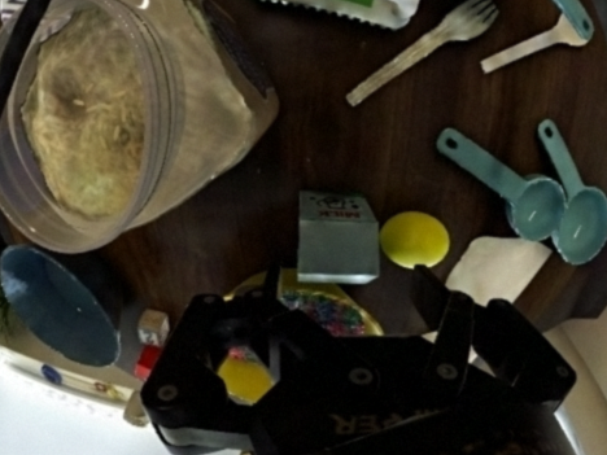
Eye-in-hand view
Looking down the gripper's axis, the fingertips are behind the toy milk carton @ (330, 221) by one inch.
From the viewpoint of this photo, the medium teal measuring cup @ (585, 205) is eight inches away.
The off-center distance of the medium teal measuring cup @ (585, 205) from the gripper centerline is eleven inches to the right.
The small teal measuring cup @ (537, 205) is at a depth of nine inches.
